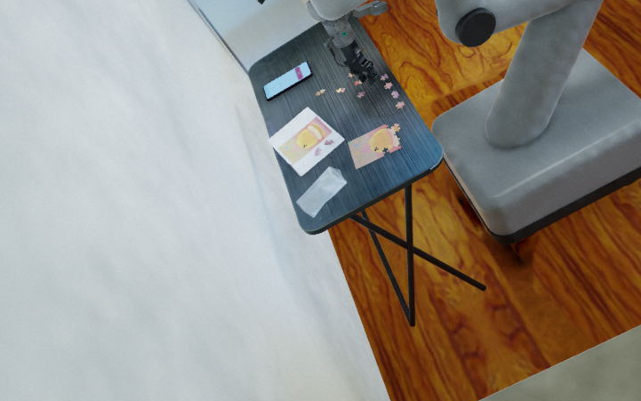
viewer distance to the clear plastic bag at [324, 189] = 1.51 m
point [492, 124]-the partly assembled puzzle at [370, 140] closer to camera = the partly assembled puzzle at [370, 140]
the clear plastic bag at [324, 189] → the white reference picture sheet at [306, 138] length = 0.22 m
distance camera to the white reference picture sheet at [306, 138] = 1.66 m
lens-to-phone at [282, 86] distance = 1.84 m
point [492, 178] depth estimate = 1.88 m
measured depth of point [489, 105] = 2.06 m
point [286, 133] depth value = 1.71 m
